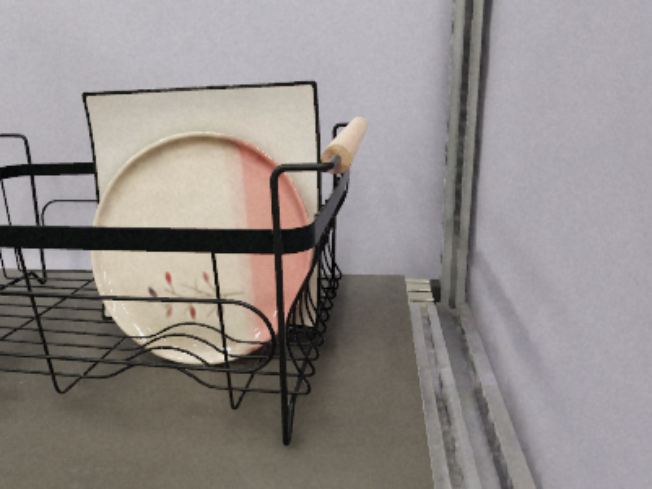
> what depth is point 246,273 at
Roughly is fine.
46 centimetres
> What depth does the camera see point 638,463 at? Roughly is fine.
26 centimetres
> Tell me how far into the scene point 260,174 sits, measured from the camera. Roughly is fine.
46 centimetres
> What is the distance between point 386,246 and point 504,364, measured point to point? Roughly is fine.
25 centimetres
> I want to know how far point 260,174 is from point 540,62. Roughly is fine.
24 centimetres
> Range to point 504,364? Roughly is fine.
51 centimetres
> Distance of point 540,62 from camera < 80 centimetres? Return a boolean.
True
